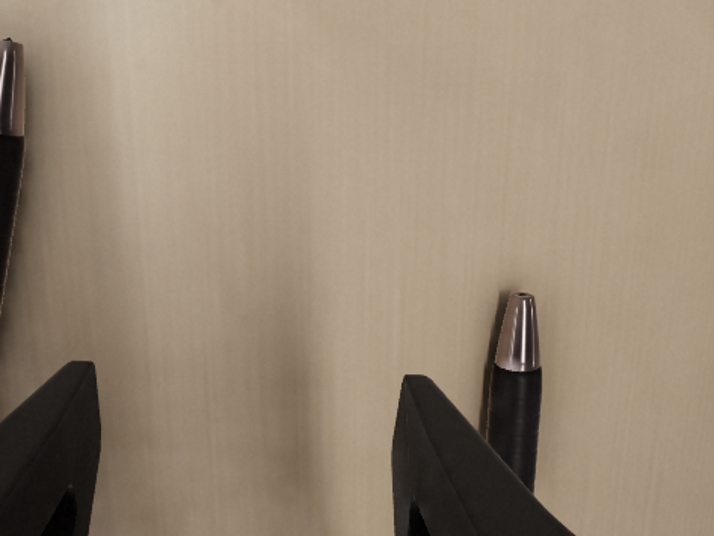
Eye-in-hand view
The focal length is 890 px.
I want to know how far point <518, 162> is from the camera.
Answer:
18.8 centimeters from the camera.
Estimate the distance from the camera to point <73, 70>.
Answer:
Depth: 15.5 centimeters.
What's the distance between point <73, 70> and point <286, 480>?
Answer:
That's roughly 9.4 centimeters.
Depth estimate for point <452, 518>, please.
Answer:
Looks like 8.3 centimeters.
Which would the camera see as farther away: point <286, 480> or point <266, 27>?
Answer:
Point <286, 480>, by depth.
Give me the range from the camera to point <388, 100>.
Answer:
17.6 centimeters.
